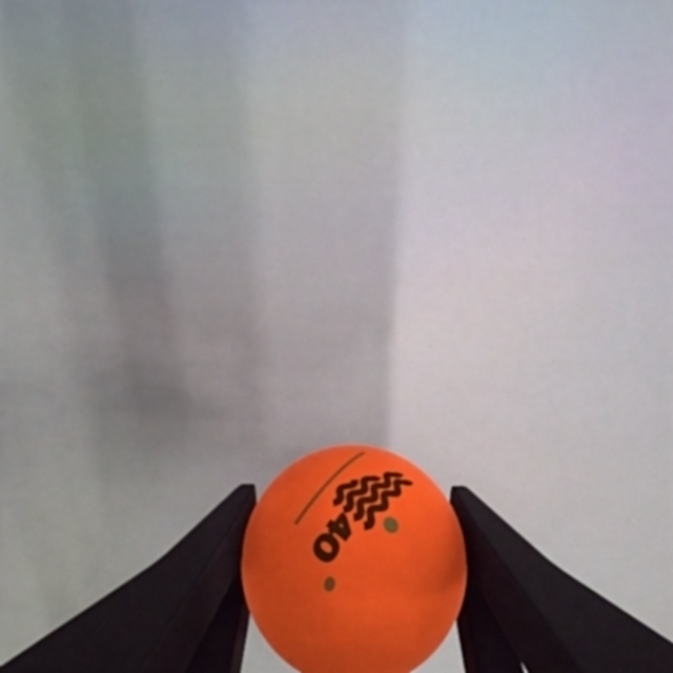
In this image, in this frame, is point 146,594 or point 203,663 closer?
point 146,594

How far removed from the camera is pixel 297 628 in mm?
83

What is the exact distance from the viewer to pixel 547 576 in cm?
7.2

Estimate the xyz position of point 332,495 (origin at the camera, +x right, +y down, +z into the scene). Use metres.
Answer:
(-0.001, 0.026, 0.088)

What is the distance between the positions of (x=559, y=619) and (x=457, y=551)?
0.030 metres

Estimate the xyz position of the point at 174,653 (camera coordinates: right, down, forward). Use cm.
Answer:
(-1.9, 3.7, 6.3)

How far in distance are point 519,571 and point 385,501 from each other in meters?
0.022

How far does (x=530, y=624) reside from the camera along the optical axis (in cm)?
6.6

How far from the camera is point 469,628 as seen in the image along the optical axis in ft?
0.308

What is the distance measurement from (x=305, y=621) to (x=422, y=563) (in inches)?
0.77

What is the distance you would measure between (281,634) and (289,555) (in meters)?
0.013

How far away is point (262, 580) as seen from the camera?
0.286ft

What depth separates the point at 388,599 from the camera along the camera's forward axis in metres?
0.081

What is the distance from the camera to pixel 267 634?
89mm

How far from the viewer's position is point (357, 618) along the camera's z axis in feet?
0.265

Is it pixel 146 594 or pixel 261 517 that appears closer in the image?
pixel 146 594

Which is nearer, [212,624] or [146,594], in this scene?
[146,594]
